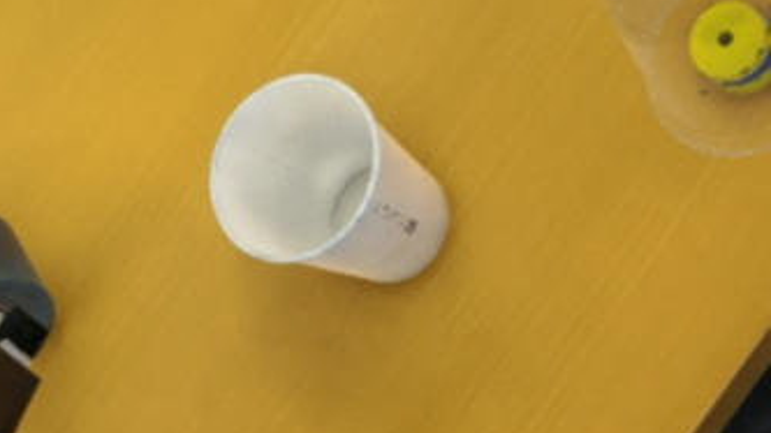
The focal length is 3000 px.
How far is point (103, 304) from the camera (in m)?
1.56
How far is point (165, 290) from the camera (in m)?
1.54
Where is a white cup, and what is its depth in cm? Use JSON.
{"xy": [334, 197], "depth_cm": 149.4}
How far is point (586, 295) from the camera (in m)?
1.43
